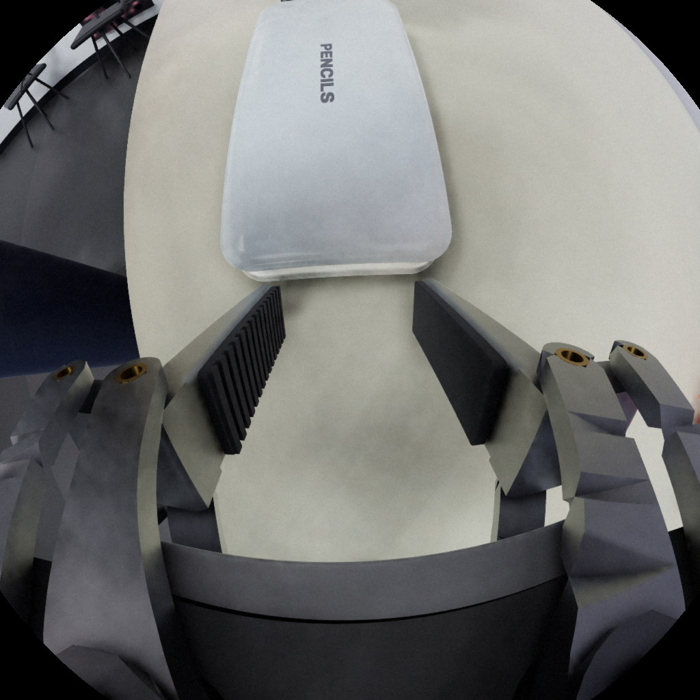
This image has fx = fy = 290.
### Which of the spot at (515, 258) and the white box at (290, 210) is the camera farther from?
the spot at (515, 258)

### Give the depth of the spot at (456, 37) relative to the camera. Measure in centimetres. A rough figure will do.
about 12 cm

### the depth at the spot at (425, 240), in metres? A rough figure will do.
about 0.10 m

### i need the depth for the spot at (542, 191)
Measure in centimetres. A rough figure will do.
about 12 cm

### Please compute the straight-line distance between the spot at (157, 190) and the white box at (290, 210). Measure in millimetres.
about 97 mm

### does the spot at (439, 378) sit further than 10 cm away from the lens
no

